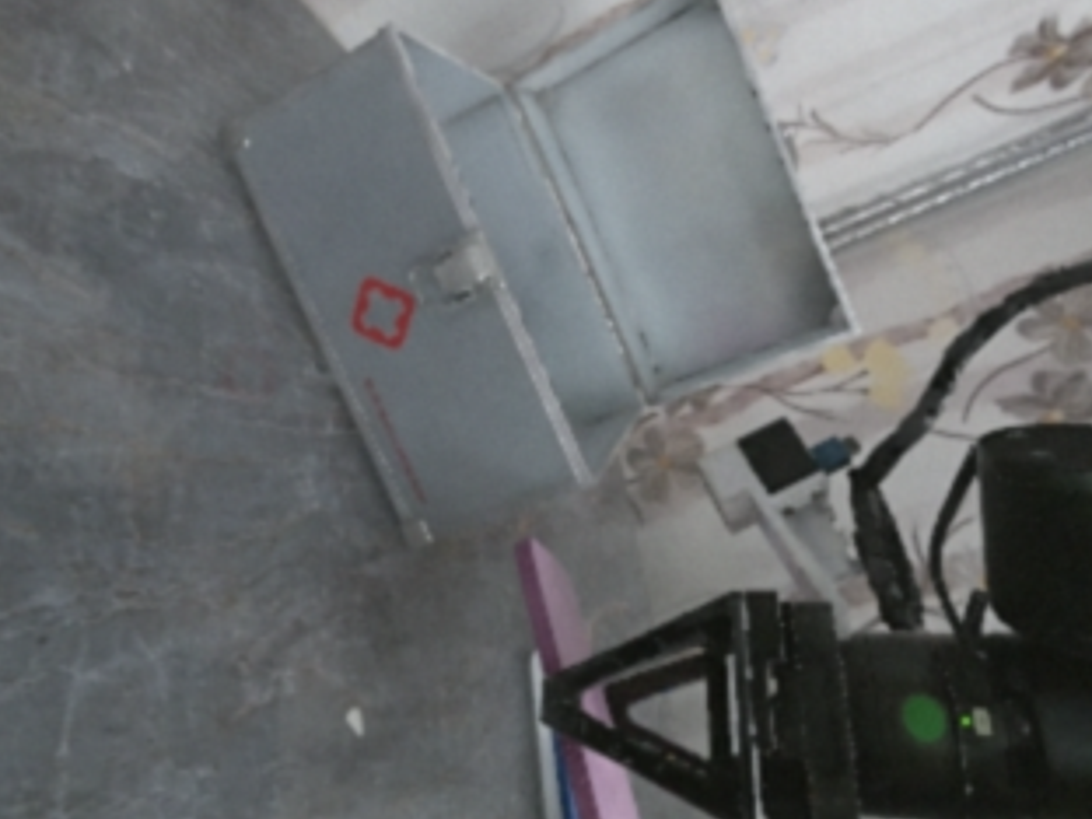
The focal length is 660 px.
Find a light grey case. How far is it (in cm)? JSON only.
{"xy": [460, 414], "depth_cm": 35.2}
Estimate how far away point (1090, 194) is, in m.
0.77
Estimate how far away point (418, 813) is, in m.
0.31
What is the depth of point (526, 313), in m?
0.49
